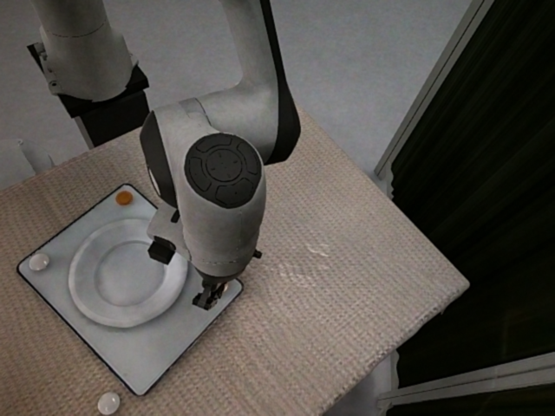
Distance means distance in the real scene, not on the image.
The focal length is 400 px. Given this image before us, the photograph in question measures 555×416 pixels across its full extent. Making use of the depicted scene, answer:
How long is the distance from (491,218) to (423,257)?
227 mm

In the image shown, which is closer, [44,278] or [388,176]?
[44,278]

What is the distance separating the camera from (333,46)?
206.9 cm

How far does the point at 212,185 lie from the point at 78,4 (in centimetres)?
50.5

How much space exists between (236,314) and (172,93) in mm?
1395

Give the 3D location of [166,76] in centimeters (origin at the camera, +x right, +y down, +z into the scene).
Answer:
(-50.7, -60.2, 184.1)

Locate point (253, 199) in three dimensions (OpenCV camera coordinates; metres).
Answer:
(-0.021, -0.007, 0.360)

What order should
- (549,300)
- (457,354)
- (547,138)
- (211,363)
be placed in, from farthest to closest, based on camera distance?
(457,354)
(547,138)
(549,300)
(211,363)

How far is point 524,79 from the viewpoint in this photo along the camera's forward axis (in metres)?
0.81

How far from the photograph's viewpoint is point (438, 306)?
0.70 meters

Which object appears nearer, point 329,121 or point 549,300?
point 549,300

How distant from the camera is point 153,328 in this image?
0.62 metres

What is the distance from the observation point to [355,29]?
7.060ft

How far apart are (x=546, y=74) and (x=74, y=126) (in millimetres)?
1617

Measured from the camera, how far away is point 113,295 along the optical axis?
639mm

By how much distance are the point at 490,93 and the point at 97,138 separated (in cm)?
89.5

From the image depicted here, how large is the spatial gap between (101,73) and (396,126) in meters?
1.41

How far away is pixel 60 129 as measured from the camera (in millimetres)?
1639

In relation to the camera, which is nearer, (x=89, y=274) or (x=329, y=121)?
(x=89, y=274)

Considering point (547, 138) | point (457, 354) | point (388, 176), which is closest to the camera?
point (547, 138)

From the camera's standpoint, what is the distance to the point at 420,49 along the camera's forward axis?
2134 millimetres

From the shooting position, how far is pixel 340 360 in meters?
0.64

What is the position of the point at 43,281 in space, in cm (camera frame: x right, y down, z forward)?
(-37.2, 11.7, 63.9)
